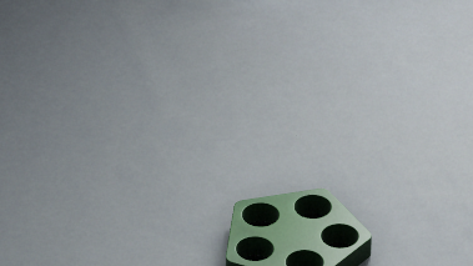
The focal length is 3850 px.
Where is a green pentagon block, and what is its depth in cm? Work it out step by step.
Location: (313, 236)
Edge pixels: (227, 244), (371, 244)
Apparent size = 371 - 227 = 144 px
True size ≈ 5.0 cm
Depth = focal length · true size / apparent size = 3850 · 5.0 / 144 = 133.7 cm
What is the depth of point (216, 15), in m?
1.44
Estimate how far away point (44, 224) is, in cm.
134.1
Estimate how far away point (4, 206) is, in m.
1.35
